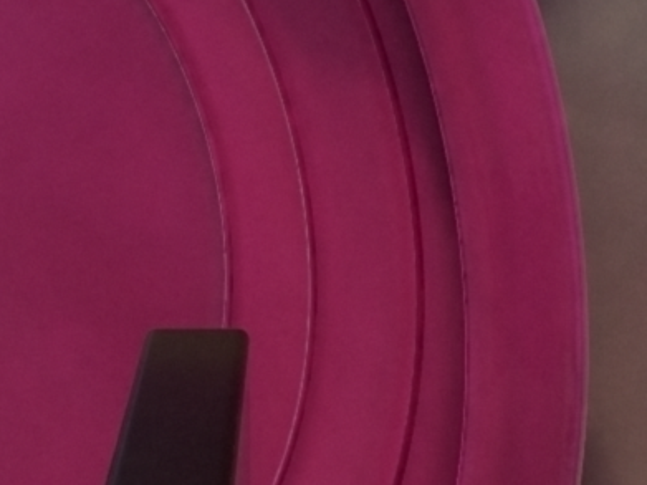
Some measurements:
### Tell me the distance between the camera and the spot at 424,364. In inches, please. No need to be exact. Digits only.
7

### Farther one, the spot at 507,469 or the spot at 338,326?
spot at 338,326

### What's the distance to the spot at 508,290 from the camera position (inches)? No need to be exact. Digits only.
6

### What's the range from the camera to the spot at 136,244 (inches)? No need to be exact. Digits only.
8

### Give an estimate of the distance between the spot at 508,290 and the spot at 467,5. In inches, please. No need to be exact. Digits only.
1

